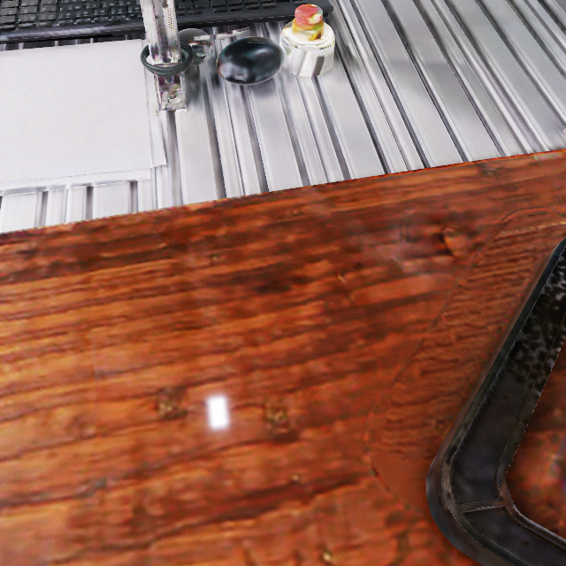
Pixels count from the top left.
Guess how far the emergency stop button located at (314,38) is from the lens. Use cm.
=> 59.3
Guess how far point (299,366) is from the lens. Use cm.
=> 41.3
Guess how far the pale rectangular sheet located at (131,176) is from the lens. Use cm.
=> 52.0
Guess how far the black mouse located at (256,62) is from the lens. Use cm.
=> 57.4
Guess how far point (546,31) is from the lens. Use cm.
=> 67.8
Guess how far point (336,555) is from the lens. Use cm.
=> 34.0
